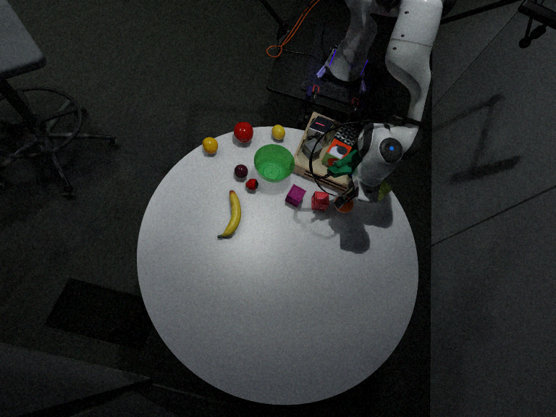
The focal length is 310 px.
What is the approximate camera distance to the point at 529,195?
4.571 feet

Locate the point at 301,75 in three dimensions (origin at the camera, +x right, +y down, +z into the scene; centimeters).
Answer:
(10.7, -60.3, 140.4)

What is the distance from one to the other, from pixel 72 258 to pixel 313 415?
1500 millimetres

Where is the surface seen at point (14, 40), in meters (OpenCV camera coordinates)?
(-1.068, -0.679, 1.252)

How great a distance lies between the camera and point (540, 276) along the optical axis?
1.238 meters

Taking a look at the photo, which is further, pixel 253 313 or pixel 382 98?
pixel 382 98

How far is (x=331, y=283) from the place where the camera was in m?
1.071

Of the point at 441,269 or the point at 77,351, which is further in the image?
the point at 441,269

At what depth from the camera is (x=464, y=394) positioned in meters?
1.447

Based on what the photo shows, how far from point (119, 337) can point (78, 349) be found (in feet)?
0.598

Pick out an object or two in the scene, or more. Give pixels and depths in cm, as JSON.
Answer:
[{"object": "yellow banana", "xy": [235, 200], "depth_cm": 109.5}, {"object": "red apple", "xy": [243, 129], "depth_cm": 118.3}, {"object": "magenta cube", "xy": [292, 198], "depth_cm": 113.0}, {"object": "swivel chair", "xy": [22, 58], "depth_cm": 122.6}, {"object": "green bowl", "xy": [275, 158], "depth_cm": 121.3}]

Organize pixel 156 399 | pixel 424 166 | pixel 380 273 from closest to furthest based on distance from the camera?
pixel 380 273 < pixel 156 399 < pixel 424 166

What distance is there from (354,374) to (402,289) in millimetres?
339

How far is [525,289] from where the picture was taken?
1.284 metres

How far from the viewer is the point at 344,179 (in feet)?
4.090

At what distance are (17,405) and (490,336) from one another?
1.688 m

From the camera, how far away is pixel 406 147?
2.973 ft

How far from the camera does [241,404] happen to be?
1517mm
